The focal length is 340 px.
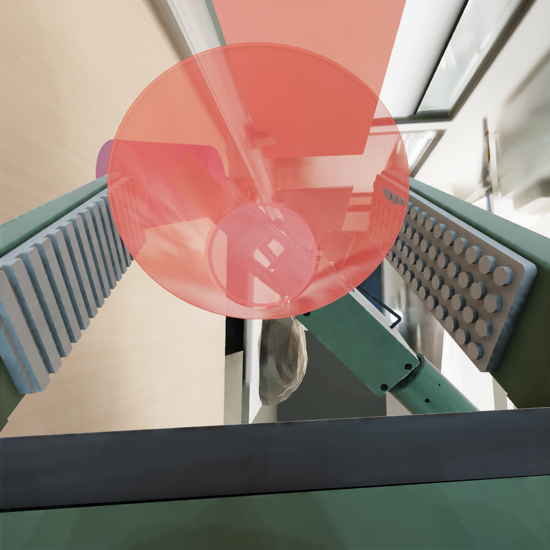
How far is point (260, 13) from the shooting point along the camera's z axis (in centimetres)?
56.1

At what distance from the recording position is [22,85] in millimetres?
273

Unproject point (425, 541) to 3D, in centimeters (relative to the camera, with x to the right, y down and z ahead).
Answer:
(0.8, 1.5, 1.8)

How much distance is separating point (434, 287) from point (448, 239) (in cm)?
1.2

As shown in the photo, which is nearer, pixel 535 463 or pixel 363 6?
pixel 535 463

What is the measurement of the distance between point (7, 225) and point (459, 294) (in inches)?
3.39

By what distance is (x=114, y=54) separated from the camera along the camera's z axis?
1.311ft

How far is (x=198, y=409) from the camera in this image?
26.28 inches

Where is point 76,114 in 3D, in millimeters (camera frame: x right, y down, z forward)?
(-197, -160, 334)

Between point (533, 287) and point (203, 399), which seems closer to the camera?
point (533, 287)

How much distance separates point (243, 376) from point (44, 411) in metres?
0.897

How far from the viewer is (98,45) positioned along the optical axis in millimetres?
370

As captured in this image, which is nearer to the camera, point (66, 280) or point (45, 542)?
point (45, 542)

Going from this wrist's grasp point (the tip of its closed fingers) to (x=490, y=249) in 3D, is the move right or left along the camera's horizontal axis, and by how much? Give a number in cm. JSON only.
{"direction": "right", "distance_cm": 4.3}

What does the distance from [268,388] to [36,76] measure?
1212 millimetres

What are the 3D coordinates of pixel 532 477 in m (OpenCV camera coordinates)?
(0.016, 0.013, 0.022)

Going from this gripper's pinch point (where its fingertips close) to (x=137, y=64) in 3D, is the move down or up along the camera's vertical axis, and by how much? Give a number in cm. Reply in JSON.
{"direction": "up", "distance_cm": 25.6}

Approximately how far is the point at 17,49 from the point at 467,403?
463mm

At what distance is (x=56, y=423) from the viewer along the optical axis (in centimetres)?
30.5

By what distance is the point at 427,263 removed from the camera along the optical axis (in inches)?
3.09

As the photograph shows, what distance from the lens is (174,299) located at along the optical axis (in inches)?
21.98

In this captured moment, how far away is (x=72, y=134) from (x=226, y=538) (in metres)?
0.397

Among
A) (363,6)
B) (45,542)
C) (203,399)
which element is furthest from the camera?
(203,399)

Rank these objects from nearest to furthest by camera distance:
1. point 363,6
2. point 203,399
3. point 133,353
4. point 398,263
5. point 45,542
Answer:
1. point 45,542
2. point 398,263
3. point 133,353
4. point 363,6
5. point 203,399

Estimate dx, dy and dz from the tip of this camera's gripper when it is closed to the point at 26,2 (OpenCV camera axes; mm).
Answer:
(-199, -199, 159)

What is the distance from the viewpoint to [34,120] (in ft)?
0.935

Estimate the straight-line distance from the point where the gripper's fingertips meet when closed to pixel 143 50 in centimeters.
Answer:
48.2
